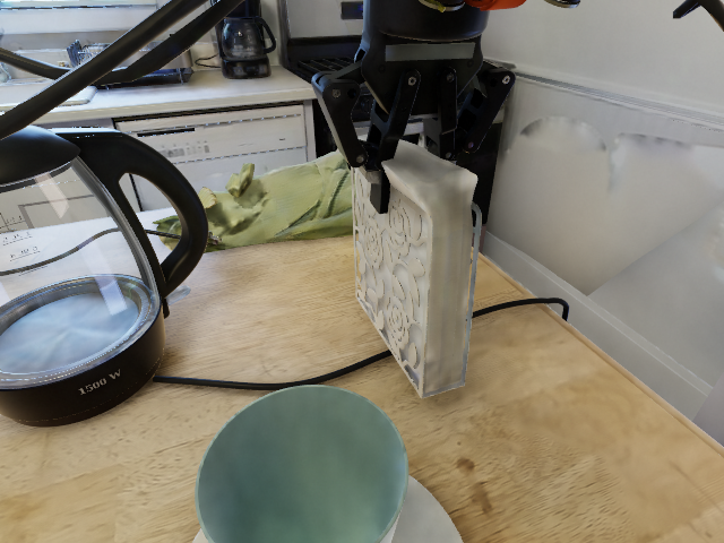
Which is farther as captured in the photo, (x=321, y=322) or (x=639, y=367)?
(x=639, y=367)

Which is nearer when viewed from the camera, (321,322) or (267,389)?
(267,389)

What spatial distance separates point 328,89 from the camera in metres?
0.259

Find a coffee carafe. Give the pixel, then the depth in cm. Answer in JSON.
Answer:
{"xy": [234, 29], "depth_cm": 164.7}

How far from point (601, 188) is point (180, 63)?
156.9 centimetres

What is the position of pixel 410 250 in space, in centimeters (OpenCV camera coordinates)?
(3.4, -1.5, 31.3)

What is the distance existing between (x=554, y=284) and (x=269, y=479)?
1841 mm

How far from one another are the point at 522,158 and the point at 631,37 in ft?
2.024

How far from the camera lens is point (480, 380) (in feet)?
1.314

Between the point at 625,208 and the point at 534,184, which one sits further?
the point at 534,184

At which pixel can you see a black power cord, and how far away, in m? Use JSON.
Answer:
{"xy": [244, 387], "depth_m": 0.380}

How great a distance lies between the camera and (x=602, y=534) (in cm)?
28.7

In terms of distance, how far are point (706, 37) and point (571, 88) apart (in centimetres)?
45.2

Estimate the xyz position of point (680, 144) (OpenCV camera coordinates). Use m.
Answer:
(0.926, -0.370, 1.275)

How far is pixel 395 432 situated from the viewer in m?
0.199

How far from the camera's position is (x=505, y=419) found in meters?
0.364

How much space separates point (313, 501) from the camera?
0.258 metres

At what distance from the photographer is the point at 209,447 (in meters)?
0.193

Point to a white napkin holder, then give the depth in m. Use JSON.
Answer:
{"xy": [393, 312], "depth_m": 0.368}

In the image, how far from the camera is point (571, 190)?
5.521 ft
